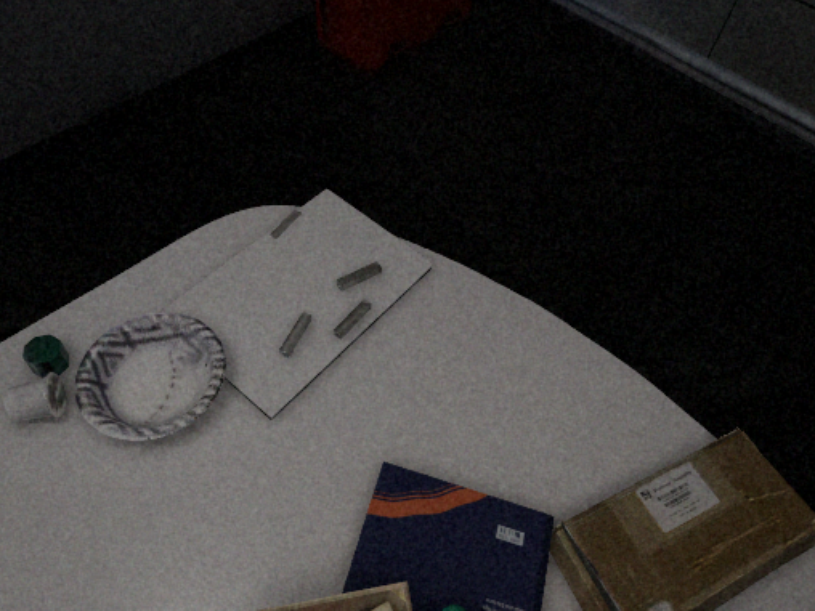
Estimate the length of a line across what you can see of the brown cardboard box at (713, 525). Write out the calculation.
True size ≈ 25.9 cm
Endpoints: (575, 599), (789, 485)
Apparent size = sqrt((789 - 575)^2 + (599 - 485)^2) = 242 px
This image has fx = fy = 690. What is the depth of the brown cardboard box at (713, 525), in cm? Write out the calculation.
Distance = focal length * true size / apparent size = 690 * 25.9 / 242 = 73.8 cm
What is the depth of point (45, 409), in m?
0.718
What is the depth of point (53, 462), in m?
0.716
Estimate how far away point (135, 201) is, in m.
1.915
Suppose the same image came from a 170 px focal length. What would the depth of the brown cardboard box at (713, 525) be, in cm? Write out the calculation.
Distance = focal length * true size / apparent size = 170 * 25.9 / 242 = 18.2 cm
